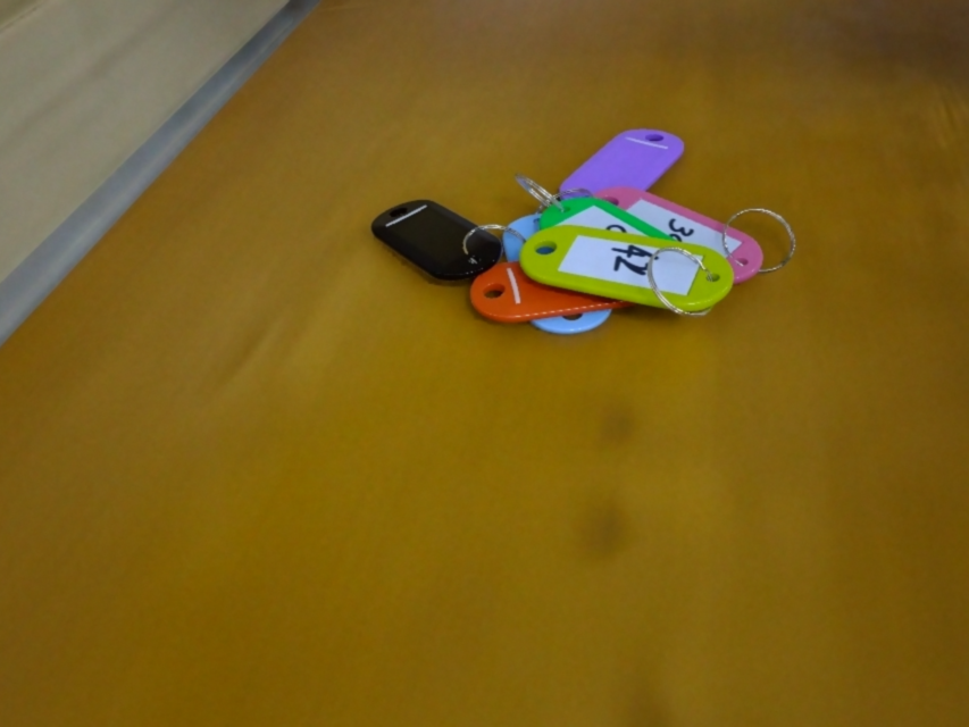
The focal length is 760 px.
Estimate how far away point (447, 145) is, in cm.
25.9
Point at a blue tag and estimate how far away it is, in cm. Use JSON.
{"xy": [585, 323], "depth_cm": 18.3}
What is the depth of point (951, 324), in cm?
17.0
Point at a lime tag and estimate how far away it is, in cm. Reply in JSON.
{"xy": [694, 277], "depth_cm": 17.3}
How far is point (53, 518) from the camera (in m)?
0.166
